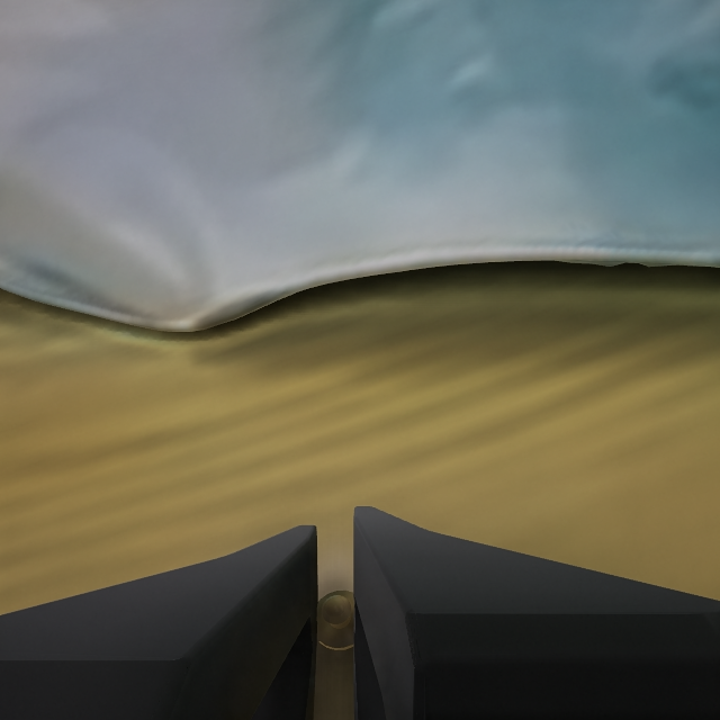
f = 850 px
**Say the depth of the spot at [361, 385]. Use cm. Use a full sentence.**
The estimated depth of the spot at [361, 385] from the camera is 15.3 centimetres.

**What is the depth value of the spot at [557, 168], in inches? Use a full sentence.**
From the viewpoint of this photo, the spot at [557, 168] is 6.2 inches away.

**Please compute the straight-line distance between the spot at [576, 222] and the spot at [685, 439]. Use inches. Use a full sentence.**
The Euclidean distance from the spot at [576, 222] to the spot at [685, 439] measures 1.7 inches.

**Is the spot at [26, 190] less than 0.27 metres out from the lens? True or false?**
True

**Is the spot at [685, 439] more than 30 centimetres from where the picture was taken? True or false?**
False

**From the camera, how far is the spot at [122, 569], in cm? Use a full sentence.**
From where the picture was taken, the spot at [122, 569] is about 13.7 centimetres away.

